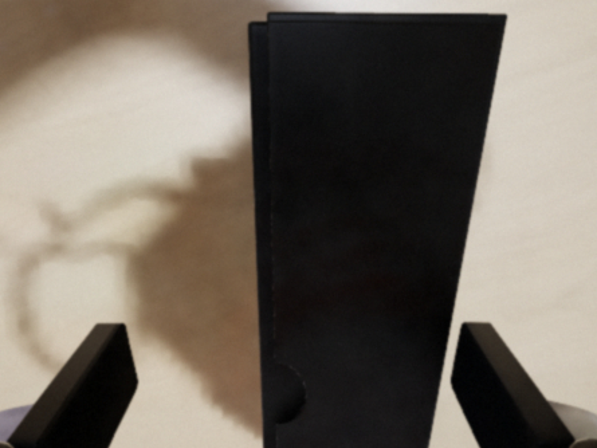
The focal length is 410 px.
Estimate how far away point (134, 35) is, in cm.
21.2
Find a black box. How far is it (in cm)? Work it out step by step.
Location: (348, 201)
Endpoints: (256, 260), (462, 260)
Size in the image = 462 - 256 = 206 px
True size: about 5.1 cm
Depth = focal length * true size / size in the image = 410 * 5.1 / 206 = 10.2 cm
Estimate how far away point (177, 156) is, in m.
0.236
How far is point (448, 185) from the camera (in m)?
0.092
